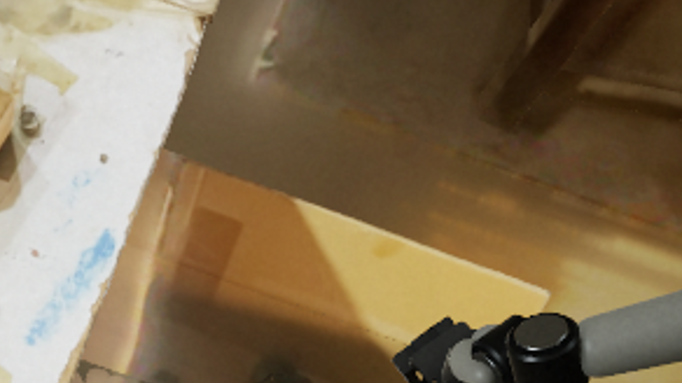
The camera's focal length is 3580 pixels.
(1) What's the z-distance of the spot at pixel (232, 342) from the camera (meters)?
Solution: 3.68
(2) How far away does the spot at pixel (484, 302) sit from the point where this was shot (meters)?
Solution: 3.50
(3) What's the distance to the spot at pixel (157, 295) from the camera position (meters)?
Solution: 3.64
(4) Determine the distance from the spot at pixel (484, 302) to the spot at pixel (323, 290). I need it in meters.
Solution: 0.16
(5) What is the distance between the camera and the spot at pixel (409, 367) (meters)?
Solution: 3.25
(6) Tell me the distance from the camera to the spot at pixel (120, 293). I need it in meters.
Solution: 3.67
